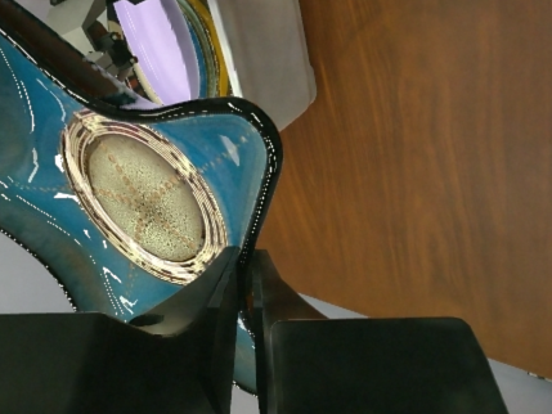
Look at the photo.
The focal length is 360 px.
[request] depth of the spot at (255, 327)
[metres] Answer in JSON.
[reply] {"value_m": 0.084}
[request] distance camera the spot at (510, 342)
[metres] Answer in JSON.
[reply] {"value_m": 0.519}
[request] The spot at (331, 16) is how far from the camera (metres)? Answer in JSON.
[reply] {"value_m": 0.466}
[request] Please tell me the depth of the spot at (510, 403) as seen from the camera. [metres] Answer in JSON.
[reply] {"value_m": 0.529}
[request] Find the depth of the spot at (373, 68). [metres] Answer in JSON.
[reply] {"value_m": 0.462}
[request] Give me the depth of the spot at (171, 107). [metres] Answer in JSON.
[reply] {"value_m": 0.100}
